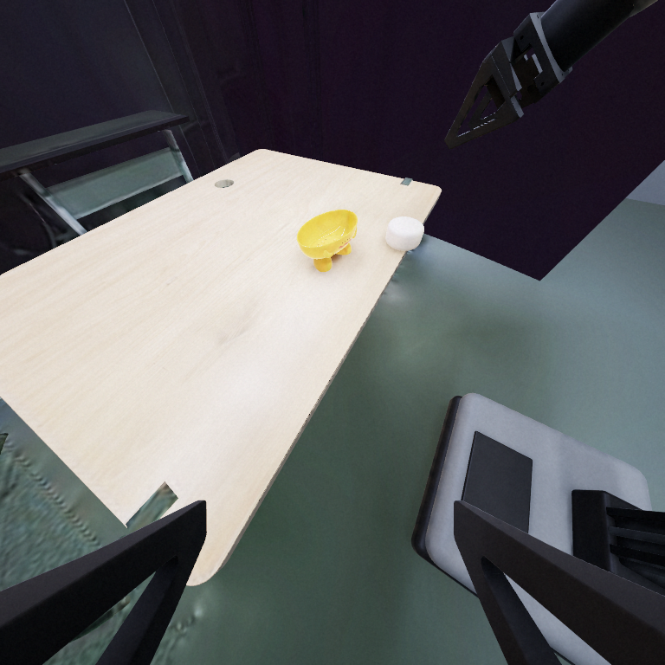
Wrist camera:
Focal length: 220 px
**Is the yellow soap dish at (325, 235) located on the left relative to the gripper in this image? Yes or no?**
yes

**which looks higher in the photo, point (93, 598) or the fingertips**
the fingertips

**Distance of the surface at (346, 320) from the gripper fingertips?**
25.9 centimeters

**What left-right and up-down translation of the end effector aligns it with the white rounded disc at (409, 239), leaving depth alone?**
right: 13.8 centimeters and up: 22.8 centimeters

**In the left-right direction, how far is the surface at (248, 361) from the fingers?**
left: 10.8 centimeters

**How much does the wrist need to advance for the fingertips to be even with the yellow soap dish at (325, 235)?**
32.7 centimeters

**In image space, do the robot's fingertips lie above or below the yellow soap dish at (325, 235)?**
below

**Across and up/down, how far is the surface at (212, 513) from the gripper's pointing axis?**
left: 10.8 centimeters and down: 9.9 centimeters

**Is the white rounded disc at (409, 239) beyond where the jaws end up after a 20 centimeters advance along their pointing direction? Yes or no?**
yes

